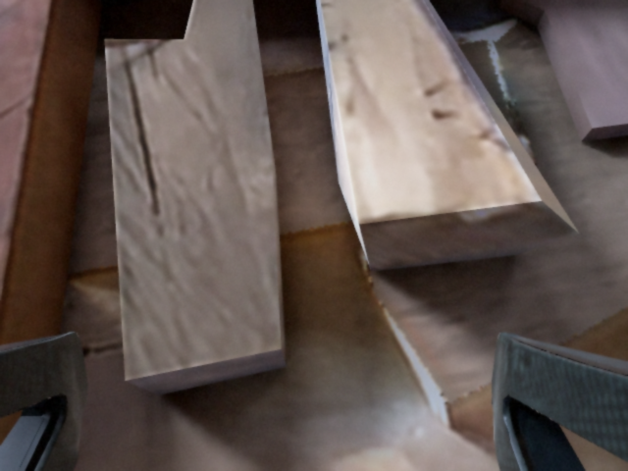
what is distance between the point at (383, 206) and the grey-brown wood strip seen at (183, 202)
6.8 centimeters
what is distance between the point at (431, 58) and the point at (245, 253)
10.1 centimeters
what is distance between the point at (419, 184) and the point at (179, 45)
11.4 centimeters
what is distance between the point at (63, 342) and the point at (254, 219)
9.2 centimeters
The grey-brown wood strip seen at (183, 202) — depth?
17.0 centimeters
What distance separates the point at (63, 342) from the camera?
8.3 centimeters
